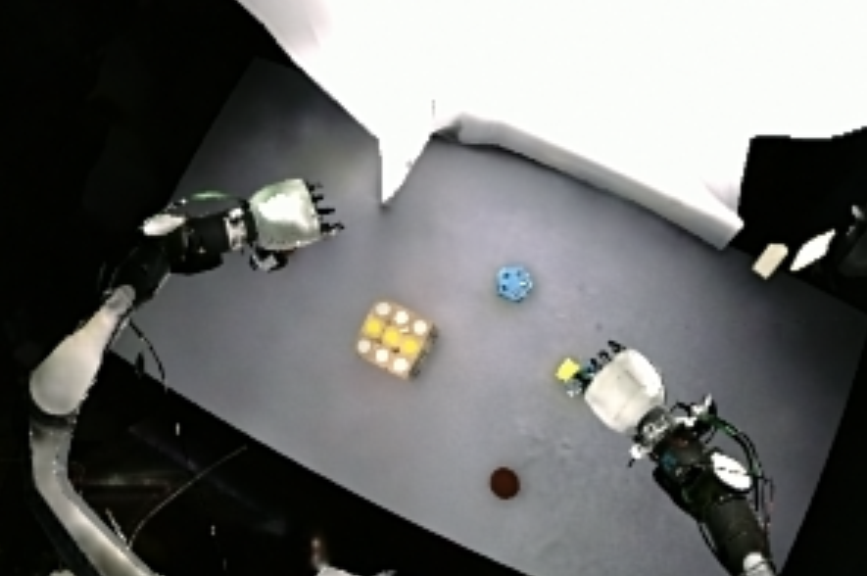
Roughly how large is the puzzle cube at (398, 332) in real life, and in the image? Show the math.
Physical span ≈ 8.6 cm
Edge pixels: (382, 366), (409, 311)
Span in pixels = sqrt((409 - 382)^2 + (366 - 311)^2) = 61 px
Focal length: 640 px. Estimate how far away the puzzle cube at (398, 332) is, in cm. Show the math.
Distance from the camera = focal length * physical span / span in pixels = 640 * 8.6 / 61 = 90.2 cm
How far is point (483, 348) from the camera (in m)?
0.959
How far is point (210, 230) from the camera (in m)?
0.778
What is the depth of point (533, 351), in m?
0.952
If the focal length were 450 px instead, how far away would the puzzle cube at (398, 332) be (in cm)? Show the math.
Distance from the camera = focal length * physical span / span in pixels = 450 * 8.6 / 61 = 63.4 cm
